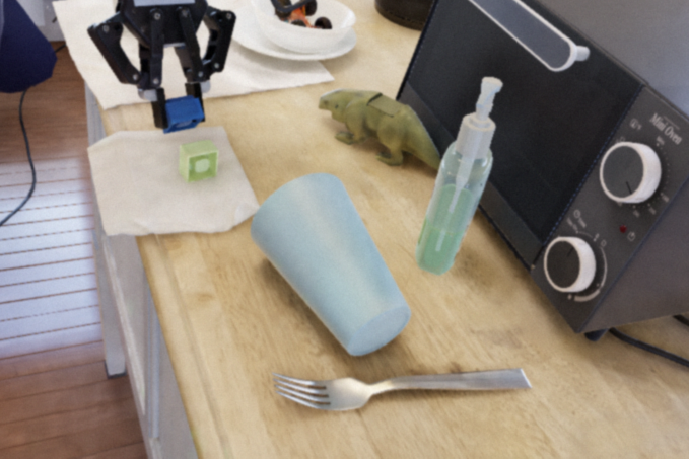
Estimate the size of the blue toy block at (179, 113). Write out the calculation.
Actual size ≈ 3.3 cm
Edges: (166, 116), (201, 109)
Apparent size = √((201 − 166)² + (116 − 109)²) = 36 px
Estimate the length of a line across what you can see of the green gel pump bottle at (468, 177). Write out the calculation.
Actual size ≈ 4.1 cm
Edges: (440, 167), (485, 183)
Apparent size = √((485 − 440)² + (183 − 167)²) = 48 px
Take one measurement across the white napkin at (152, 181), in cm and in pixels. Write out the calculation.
Actual size ≈ 14.2 cm
Edges: (94, 185), (246, 177)
Apparent size = √((246 − 94)² + (185 − 177)²) = 152 px
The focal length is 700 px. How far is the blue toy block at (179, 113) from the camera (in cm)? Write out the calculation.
Distance from the camera = focal length × actual size ÷ apparent size = 700 × 3.3 ÷ 36 = 64.2 cm
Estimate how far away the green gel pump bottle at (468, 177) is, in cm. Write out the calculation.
Distance from the camera = focal length × actual size ÷ apparent size = 700 × 4.1 ÷ 48 = 59.8 cm
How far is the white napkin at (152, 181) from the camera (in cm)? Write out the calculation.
Distance from the camera = focal length × actual size ÷ apparent size = 700 × 14.2 ÷ 152 = 65.4 cm
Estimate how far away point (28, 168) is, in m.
2.08
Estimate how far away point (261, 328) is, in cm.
54.1
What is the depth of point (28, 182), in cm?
202.6
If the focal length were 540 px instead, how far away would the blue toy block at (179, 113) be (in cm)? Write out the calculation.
Distance from the camera = focal length × actual size ÷ apparent size = 540 × 3.3 ÷ 36 = 49.5 cm
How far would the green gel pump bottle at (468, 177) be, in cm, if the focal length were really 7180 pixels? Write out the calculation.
Distance from the camera = focal length × actual size ÷ apparent size = 7180 × 4.1 ÷ 48 = 613.3 cm
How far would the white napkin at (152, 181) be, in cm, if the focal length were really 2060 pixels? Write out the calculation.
Distance from the camera = focal length × actual size ÷ apparent size = 2060 × 14.2 ÷ 152 = 192.4 cm
